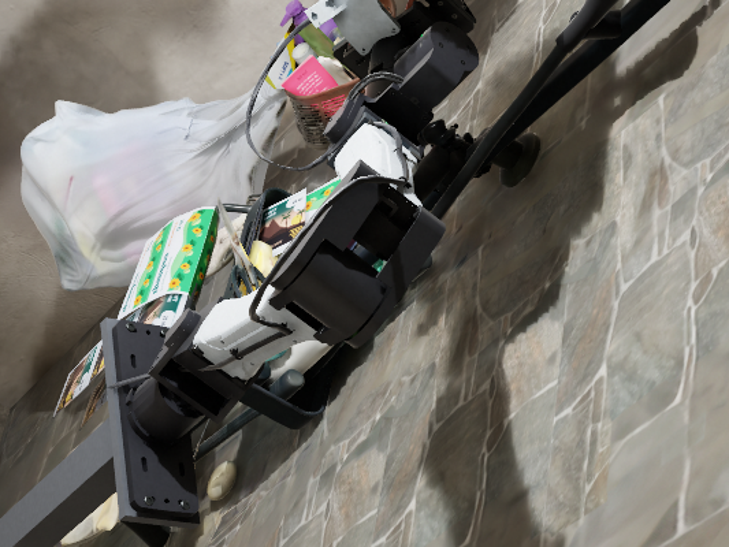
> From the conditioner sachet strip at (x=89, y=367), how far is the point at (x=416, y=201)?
3 feet
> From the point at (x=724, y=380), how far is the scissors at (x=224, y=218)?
3 feet
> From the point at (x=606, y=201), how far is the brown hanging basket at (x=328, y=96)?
2 feet
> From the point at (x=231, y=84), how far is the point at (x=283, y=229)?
2 feet
